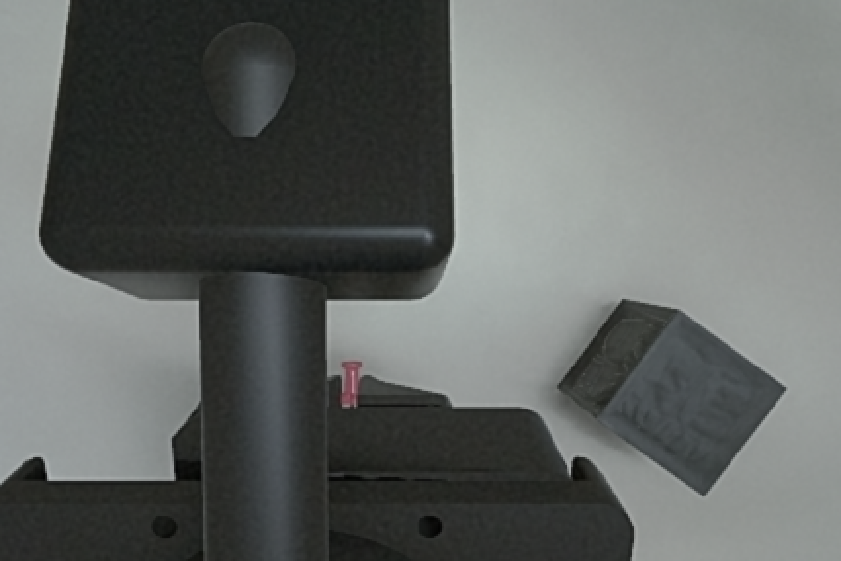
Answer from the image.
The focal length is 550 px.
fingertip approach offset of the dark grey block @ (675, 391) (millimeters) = 24
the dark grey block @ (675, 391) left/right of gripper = right
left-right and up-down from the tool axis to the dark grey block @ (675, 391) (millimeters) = right by 124; down by 11
